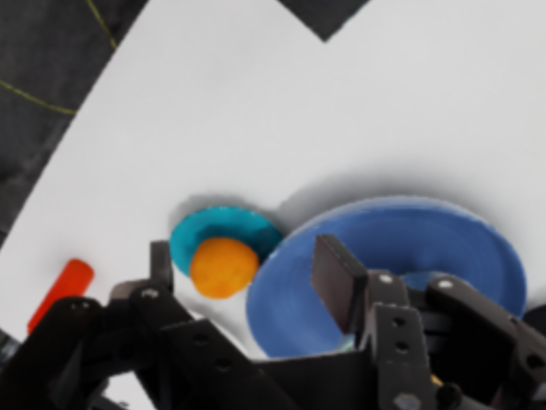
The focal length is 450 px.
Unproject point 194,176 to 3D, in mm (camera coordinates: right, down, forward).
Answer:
(-62, -22, 348)

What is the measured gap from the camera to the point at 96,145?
13.33 inches

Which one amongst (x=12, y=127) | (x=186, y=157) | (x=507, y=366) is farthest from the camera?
(x=12, y=127)

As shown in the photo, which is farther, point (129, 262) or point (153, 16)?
point (129, 262)

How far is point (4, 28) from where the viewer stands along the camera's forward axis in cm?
104.0

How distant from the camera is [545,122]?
0.927ft

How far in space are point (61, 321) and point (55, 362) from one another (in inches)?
0.62

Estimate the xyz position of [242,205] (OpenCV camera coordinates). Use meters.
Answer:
(-0.024, 0.001, 0.360)

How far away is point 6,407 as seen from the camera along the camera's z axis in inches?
2.63

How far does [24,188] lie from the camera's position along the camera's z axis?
1.42m

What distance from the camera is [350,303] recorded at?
13.9 cm

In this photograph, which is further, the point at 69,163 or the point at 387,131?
the point at 69,163

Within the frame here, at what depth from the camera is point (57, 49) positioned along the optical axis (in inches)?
42.54

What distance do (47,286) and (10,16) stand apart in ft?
3.13

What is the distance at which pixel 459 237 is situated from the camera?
346 millimetres

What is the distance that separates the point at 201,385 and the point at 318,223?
24.2cm

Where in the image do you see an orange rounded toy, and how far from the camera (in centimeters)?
(215, 278), 34.4 centimeters

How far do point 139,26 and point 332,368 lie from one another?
0.26 m
